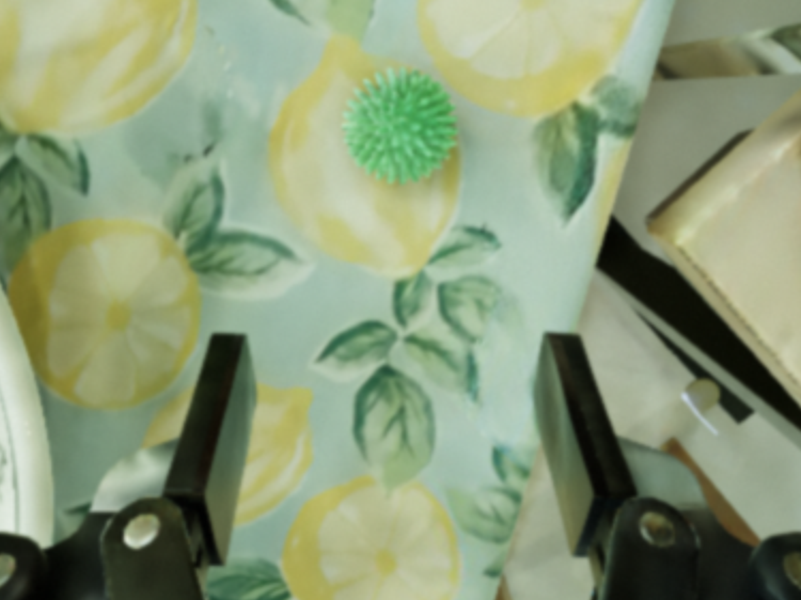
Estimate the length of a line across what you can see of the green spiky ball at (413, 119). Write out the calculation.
Real size ≈ 3.6 cm
Edge pixels: (348, 146), (453, 104)
Apparent size = √((453 − 348)² + (146 − 104)²) = 113 px
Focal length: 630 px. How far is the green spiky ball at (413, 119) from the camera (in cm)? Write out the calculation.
Depth = focal length × real size ÷ apparent size = 630 × 3.6 ÷ 113 = 20.1 cm
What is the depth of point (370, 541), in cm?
26.2
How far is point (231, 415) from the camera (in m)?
0.117
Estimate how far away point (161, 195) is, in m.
0.236
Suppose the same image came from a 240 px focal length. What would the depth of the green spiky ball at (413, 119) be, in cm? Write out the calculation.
Depth = focal length × real size ÷ apparent size = 240 × 3.6 ÷ 113 = 7.6 cm
